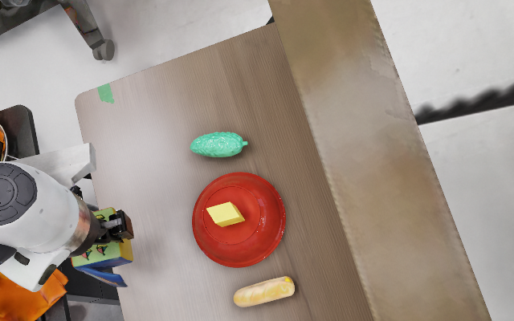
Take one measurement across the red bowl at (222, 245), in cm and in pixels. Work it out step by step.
Actual size ≈ 15.7 cm
Edges: (204, 253), (272, 186)
Apparent size = √((272 - 204)² + (253 - 186)²) = 95 px
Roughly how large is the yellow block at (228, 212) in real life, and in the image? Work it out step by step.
Actual size ≈ 4.2 cm
Edges: (212, 218), (238, 210)
Apparent size = √((238 - 212)² + (218 - 210)²) = 27 px
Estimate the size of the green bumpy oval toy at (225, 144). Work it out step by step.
Actual size ≈ 9.5 cm
Edges: (191, 144), (247, 144)
Apparent size = 247 - 191 = 56 px
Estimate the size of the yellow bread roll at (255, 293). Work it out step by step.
Actual size ≈ 9.9 cm
Edges: (233, 299), (293, 284)
Apparent size = √((293 - 233)² + (299 - 284)²) = 62 px
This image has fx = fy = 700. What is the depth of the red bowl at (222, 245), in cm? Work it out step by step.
Distance from the camera = focal length · actual size / apparent size = 700 · 15.7 / 95 = 115.7 cm
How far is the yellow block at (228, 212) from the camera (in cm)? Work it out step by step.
Distance from the camera = focal length · actual size / apparent size = 700 · 4.2 / 27 = 108.9 cm
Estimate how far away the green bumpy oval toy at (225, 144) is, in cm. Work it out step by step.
Distance from the camera = focal length · actual size / apparent size = 700 · 9.5 / 56 = 118.8 cm
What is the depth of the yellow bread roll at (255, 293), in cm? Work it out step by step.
Distance from the camera = focal length · actual size / apparent size = 700 · 9.9 / 62 = 111.8 cm
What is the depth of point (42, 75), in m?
2.086
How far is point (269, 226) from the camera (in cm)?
111.9
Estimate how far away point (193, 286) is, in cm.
115.8
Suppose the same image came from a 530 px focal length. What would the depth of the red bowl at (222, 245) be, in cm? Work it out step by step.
Distance from the camera = focal length · actual size / apparent size = 530 · 15.7 / 95 = 87.6 cm
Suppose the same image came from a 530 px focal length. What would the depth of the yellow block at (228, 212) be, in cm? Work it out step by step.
Distance from the camera = focal length · actual size / apparent size = 530 · 4.2 / 27 = 82.4 cm
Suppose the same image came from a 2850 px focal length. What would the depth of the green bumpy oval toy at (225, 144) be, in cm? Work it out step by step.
Distance from the camera = focal length · actual size / apparent size = 2850 · 9.5 / 56 = 483.5 cm
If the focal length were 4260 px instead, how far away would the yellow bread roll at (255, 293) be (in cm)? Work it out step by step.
Distance from the camera = focal length · actual size / apparent size = 4260 · 9.9 / 62 = 680.2 cm
